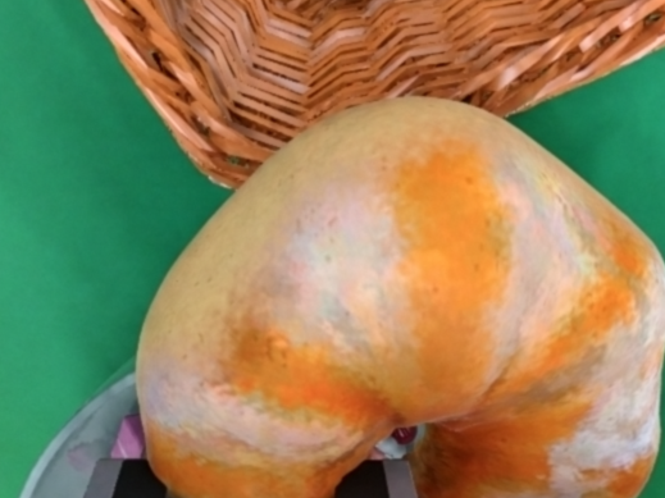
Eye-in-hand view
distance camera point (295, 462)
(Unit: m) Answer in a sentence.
Point (295, 462) sits about 0.131 m away.
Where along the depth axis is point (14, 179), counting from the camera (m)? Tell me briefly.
0.299 m.
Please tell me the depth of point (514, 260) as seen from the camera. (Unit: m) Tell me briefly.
Roughly 0.119 m from the viewpoint.
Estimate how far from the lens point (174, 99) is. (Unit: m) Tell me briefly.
Approximately 0.200 m.
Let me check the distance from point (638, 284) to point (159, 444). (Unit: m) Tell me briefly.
Around 0.089 m.
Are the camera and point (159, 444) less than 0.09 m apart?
no
